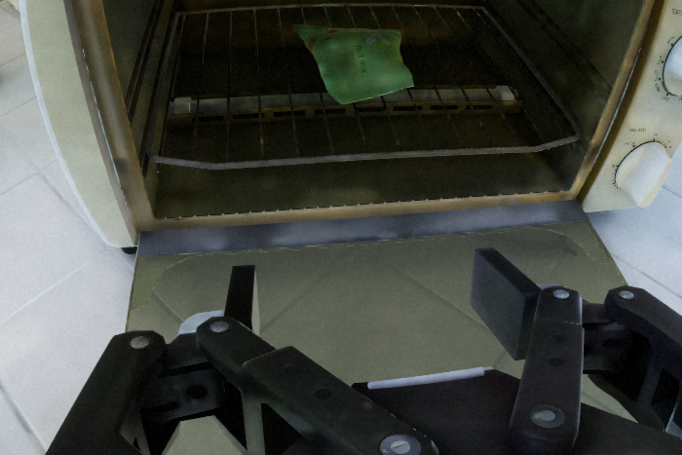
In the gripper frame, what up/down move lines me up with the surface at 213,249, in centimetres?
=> Down by 2.7 cm.
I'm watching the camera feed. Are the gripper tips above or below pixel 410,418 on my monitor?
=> Above.
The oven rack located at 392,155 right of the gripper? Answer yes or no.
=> Yes.
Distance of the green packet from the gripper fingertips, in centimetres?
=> 16.1 cm.
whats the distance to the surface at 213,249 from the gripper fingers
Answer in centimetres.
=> 11.7 cm.
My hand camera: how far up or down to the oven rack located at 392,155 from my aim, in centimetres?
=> Up by 2.3 cm.
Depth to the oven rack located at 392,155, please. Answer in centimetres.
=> 26.0 cm.
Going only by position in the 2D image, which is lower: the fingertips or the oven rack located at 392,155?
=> The fingertips.
